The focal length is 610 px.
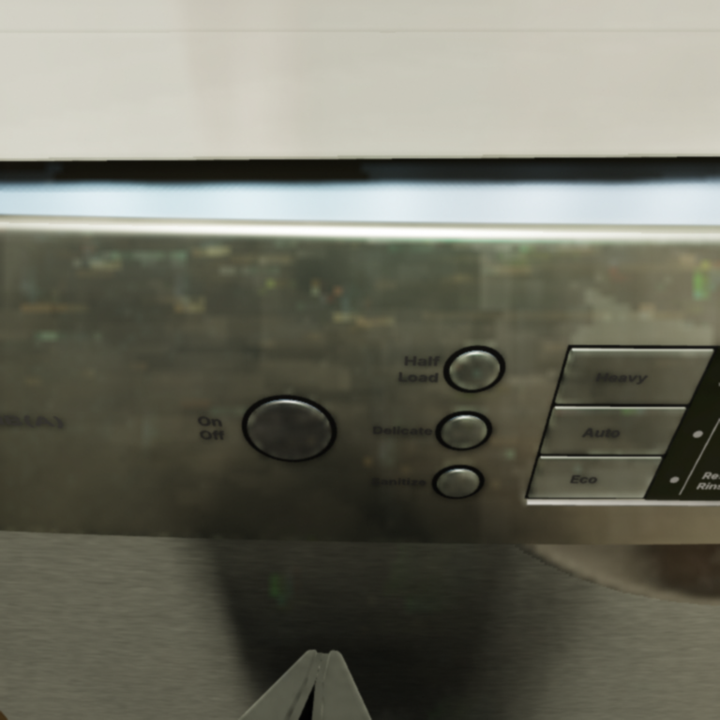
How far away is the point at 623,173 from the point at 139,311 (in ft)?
0.348

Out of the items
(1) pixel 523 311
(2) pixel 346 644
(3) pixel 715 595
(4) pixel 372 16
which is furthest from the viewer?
(2) pixel 346 644

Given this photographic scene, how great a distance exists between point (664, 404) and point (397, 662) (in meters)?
0.148

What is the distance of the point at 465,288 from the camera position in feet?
0.387

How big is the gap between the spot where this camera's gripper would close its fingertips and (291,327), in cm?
6.4

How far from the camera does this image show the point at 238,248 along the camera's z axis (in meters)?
0.113

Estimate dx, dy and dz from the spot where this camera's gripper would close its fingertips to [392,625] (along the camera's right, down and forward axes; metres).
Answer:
(0.017, 0.038, 0.105)

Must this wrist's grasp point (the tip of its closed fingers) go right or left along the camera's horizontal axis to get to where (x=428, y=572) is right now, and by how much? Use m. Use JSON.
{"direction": "right", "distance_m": 0.027}

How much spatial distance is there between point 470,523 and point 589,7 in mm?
122

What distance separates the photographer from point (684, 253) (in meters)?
0.113

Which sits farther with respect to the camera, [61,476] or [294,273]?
[61,476]

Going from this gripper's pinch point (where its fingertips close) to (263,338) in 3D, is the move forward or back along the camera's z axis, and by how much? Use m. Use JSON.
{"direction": "forward", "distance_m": 0.023}

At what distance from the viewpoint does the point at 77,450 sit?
0.150m

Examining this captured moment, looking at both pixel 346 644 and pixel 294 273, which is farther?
pixel 346 644

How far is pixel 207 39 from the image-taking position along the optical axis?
0.324 ft

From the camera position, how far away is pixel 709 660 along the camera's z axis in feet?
0.746

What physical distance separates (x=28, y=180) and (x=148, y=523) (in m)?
0.094

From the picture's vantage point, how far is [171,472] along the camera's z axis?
0.154 m

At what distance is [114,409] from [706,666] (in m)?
0.233

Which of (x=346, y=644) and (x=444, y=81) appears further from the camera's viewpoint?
(x=346, y=644)

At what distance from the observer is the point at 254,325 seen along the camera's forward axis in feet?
0.408

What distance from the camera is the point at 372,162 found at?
13.4 centimetres

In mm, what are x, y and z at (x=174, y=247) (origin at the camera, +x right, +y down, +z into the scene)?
(-35, -21, 113)

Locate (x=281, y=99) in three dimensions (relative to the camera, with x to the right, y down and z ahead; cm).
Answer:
(-1.4, -4.5, 10.5)

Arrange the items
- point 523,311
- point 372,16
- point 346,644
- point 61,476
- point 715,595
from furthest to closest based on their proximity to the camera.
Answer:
point 346,644 > point 715,595 > point 61,476 > point 523,311 > point 372,16

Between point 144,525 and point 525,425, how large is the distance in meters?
0.107

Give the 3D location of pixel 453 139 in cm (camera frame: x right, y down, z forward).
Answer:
(1.7, -4.0, 11.0)
